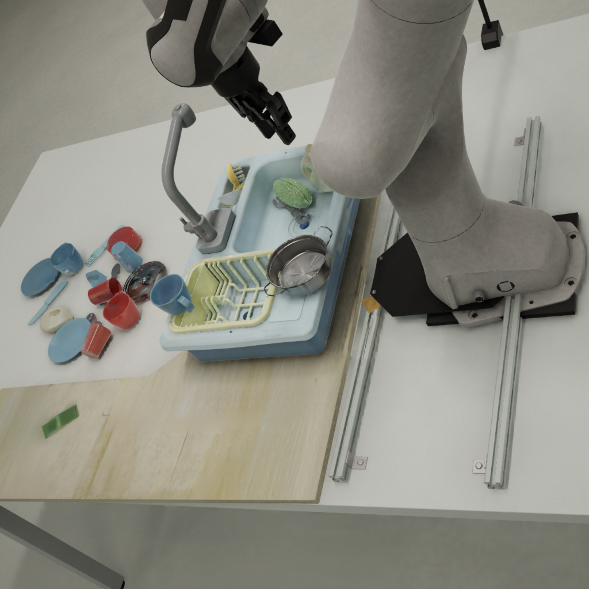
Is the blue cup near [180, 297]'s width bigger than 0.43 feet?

Nope

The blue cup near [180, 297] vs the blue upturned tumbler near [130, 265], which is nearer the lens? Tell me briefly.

Going with the blue cup.

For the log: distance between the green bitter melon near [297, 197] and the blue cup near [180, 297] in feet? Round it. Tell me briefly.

Roughly 1 foot.

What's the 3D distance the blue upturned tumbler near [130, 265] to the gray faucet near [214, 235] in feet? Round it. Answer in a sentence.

That's roughly 1 foot.

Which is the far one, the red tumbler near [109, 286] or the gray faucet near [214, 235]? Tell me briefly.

Probably the red tumbler.

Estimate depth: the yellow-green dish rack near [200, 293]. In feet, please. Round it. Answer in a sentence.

Its depth is about 4 feet.

